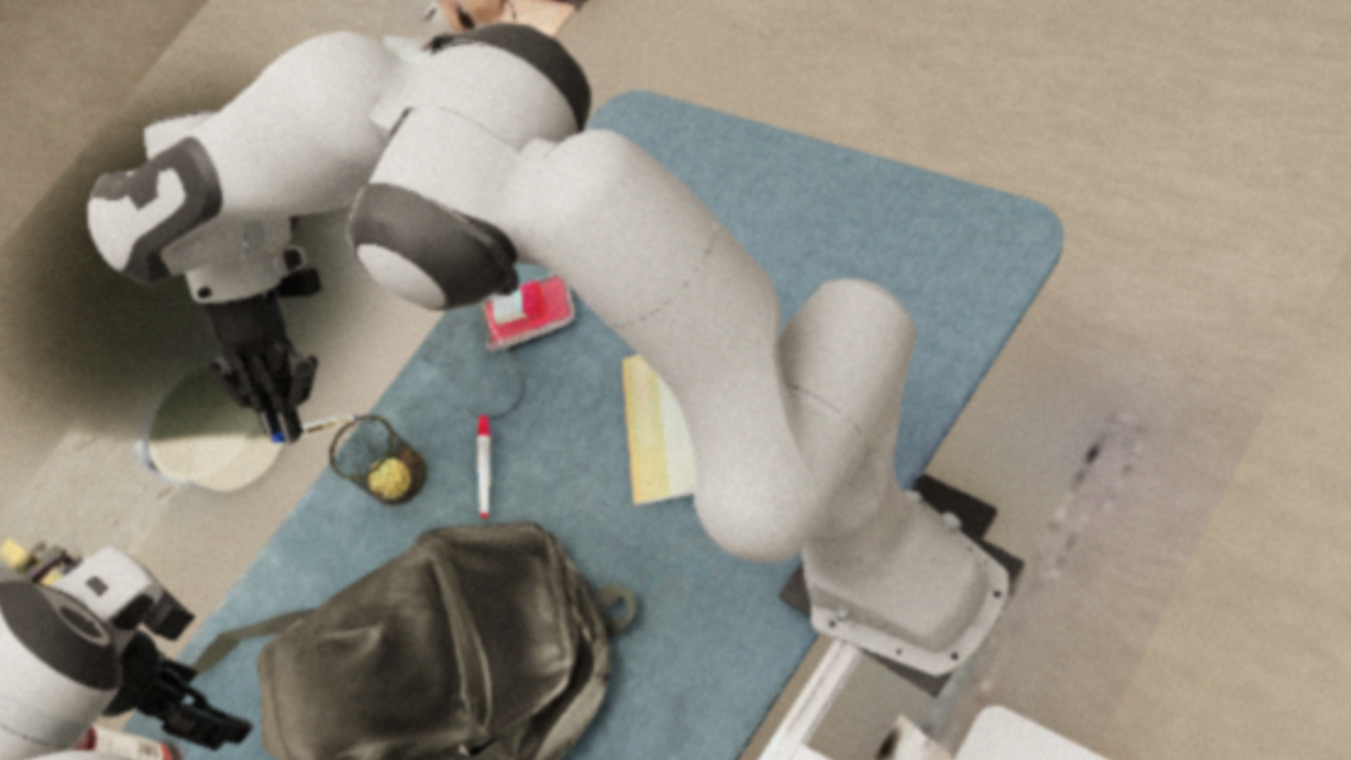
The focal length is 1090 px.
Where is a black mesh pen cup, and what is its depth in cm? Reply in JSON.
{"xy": [409, 453], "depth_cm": 138.8}
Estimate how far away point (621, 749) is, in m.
1.199
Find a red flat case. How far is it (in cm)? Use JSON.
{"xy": [560, 301], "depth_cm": 146.6}
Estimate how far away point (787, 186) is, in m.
1.450
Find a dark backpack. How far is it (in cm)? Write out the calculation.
Pixel: (406, 668)
Endpoints: (276, 759), (625, 587)
Size in the image = sqrt((625 - 276)^2 + (759 - 587)^2) = 389 px
Physical size: about 44.3 cm
Depth = focal length * physical size / size in the image = 1090 * 44.3 / 389 = 124.1 cm
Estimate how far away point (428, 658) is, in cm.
123.0
